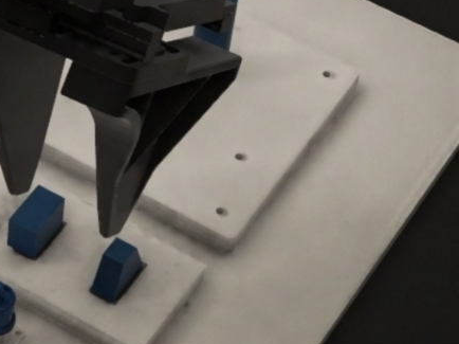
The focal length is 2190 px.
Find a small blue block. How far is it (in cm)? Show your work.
Pixel: (108, 282)
Opposite edges: (102, 295), (130, 244)
Size in pixels = sqrt((130 - 102)^2 + (295 - 244)^2) = 58 px
Real size ≈ 2.2 cm
Distance from the camera = focal length * real size / size in pixels = 2190 * 2.2 / 58 = 83.1 cm
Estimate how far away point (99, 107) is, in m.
0.676
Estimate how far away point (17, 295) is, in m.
0.828
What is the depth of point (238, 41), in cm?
91.8
